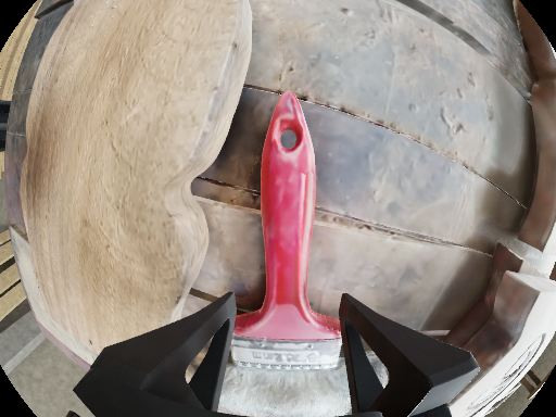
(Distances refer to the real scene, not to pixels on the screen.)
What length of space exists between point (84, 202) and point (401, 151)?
183mm

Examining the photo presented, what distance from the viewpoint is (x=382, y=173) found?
0.372 feet

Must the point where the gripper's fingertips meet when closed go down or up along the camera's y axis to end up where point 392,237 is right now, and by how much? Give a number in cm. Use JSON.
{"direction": "up", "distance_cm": 3.3}

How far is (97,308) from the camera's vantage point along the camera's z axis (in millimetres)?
104

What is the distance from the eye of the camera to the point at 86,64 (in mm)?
73

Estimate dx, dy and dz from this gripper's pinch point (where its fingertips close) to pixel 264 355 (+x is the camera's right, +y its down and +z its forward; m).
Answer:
(-0.014, 0.043, 0.009)

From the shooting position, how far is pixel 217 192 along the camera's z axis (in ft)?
0.395

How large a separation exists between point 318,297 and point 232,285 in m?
0.053

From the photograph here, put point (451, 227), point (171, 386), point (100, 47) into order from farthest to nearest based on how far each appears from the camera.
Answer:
point (451, 227), point (100, 47), point (171, 386)

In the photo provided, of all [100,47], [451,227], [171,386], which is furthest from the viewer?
[451,227]

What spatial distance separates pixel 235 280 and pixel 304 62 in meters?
0.133

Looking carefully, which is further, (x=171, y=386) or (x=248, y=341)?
(x=248, y=341)

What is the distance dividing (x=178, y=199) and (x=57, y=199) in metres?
0.094

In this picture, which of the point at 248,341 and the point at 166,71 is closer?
the point at 166,71

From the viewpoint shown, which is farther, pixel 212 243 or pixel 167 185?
pixel 212 243

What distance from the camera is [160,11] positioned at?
0.222ft

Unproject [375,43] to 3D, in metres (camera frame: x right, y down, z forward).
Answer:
(0.059, -0.100, 0.098)

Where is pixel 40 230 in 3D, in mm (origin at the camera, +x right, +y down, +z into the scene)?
(-181, 17, 96)

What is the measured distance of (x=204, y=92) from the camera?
7.7 cm

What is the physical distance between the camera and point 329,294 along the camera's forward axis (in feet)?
0.411

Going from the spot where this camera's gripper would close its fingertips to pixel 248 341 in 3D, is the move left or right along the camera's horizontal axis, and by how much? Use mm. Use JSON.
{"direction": "left", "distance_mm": 23}

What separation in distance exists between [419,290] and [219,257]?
135 millimetres

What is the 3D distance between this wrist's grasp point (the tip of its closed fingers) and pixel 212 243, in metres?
0.054

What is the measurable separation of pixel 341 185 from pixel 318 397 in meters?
0.147

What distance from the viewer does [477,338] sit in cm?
9.5

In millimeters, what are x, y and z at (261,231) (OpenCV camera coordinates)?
(-9, 13, 118)

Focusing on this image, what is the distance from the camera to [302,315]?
11.1 centimetres
